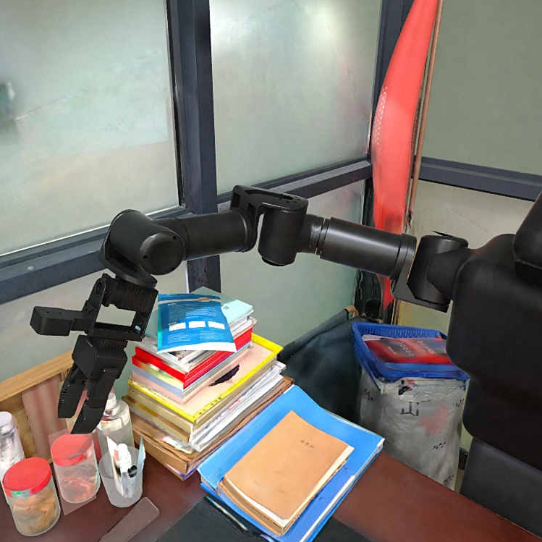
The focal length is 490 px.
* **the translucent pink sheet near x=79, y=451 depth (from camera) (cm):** 83.5
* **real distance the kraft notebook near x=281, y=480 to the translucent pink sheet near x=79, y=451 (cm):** 35.3
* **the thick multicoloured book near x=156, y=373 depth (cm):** 94.3
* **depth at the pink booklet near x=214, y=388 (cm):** 98.5
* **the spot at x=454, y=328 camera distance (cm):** 85.3
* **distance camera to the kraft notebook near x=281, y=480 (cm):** 85.9
